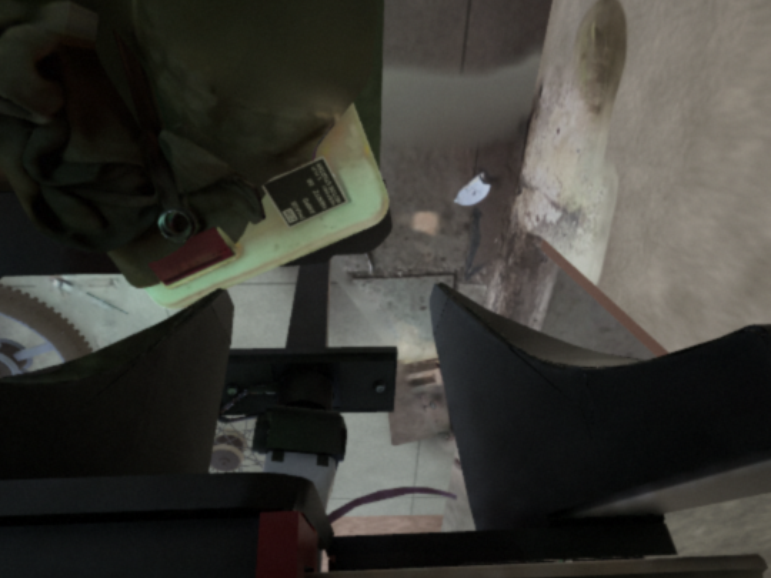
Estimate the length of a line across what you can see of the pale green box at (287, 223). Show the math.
True size ≈ 20.4 cm
Edges: (178, 309), (374, 156)
Apparent size = sqrt((374 - 178)^2 + (309 - 156)^2) = 249 px
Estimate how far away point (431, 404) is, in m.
1.682
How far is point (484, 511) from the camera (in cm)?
11.2
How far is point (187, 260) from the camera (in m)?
0.340
